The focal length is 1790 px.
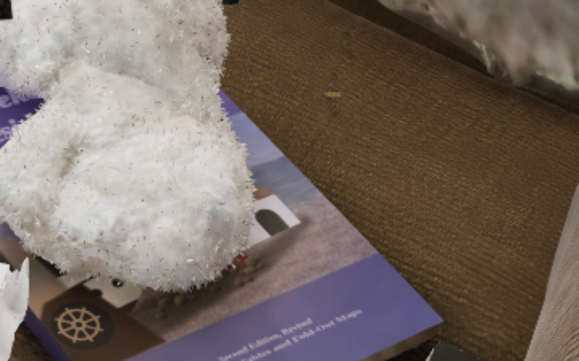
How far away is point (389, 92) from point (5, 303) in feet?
0.930

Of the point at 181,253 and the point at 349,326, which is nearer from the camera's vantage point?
the point at 181,253

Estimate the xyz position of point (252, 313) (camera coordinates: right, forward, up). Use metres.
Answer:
(-0.016, 0.749, -0.056)

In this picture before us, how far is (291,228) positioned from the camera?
2.595ft

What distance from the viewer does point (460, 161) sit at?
858 millimetres

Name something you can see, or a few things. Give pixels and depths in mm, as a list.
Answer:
- white plush toy [150, 58]: 750 mm

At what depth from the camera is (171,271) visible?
713 millimetres

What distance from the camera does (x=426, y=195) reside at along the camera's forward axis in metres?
0.835

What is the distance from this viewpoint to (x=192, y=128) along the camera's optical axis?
2.372 feet

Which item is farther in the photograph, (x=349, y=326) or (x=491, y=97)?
(x=491, y=97)

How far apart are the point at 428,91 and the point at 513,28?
0.053m

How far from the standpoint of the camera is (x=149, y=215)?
2.298ft

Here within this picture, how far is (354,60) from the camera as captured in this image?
90.9cm

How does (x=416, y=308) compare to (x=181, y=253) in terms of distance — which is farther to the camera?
(x=416, y=308)

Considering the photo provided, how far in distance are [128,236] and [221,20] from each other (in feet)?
0.447

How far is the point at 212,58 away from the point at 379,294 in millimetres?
127

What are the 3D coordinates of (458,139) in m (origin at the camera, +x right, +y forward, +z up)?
(0.082, 0.872, 0.020)

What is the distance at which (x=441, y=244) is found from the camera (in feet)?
2.673
